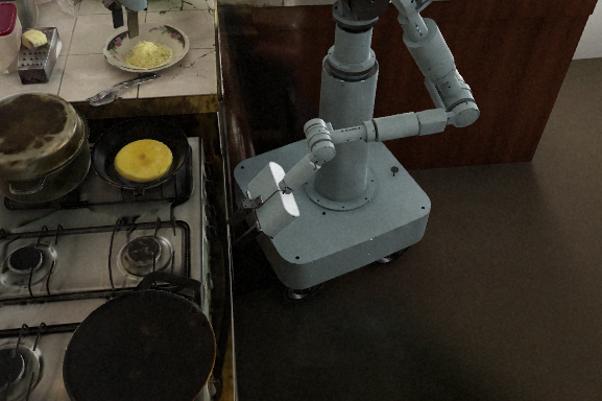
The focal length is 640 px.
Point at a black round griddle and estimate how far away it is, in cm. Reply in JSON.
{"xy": [157, 330], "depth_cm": 124.9}
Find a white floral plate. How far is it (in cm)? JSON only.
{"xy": [164, 34], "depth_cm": 179.6}
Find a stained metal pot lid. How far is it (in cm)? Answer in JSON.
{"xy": [34, 133], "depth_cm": 140.2}
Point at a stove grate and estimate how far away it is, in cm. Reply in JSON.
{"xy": [66, 295], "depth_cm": 134.0}
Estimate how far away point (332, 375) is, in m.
2.089
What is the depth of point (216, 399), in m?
1.319
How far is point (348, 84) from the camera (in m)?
1.791
